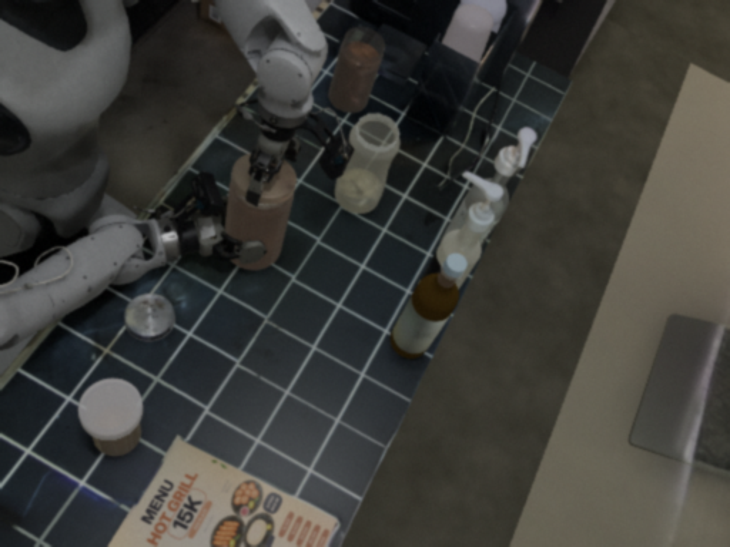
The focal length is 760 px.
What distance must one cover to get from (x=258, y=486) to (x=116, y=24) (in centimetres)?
77.4

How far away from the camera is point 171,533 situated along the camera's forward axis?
1157mm

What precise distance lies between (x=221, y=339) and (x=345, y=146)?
0.409 meters

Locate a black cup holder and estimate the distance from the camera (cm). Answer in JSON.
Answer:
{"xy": [446, 77], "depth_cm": 153.3}

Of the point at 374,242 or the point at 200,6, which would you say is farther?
the point at 200,6

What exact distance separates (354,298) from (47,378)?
54.4cm

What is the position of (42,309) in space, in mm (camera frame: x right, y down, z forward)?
(-460, 52, 1083)

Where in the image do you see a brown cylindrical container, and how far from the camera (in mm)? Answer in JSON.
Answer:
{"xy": [350, 61], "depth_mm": 1516}

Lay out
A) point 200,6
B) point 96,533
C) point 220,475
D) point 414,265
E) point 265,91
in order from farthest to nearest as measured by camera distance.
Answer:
1. point 200,6
2. point 414,265
3. point 220,475
4. point 96,533
5. point 265,91

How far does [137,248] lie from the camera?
4.077ft

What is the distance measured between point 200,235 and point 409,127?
0.577 metres

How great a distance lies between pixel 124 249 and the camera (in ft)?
4.002

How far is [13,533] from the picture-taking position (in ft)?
3.658

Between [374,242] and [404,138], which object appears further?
[404,138]

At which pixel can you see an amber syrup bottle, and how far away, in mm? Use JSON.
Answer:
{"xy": [437, 295], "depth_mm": 1206}

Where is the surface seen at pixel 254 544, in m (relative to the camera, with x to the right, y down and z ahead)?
(-0.171, 0.419, 1.173)

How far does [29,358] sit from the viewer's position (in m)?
1.245

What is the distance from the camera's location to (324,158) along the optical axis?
1.161 metres

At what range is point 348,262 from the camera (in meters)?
1.457

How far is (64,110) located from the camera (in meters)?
1.170

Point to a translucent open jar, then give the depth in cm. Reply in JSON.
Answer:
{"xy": [367, 191], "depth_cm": 144.6}
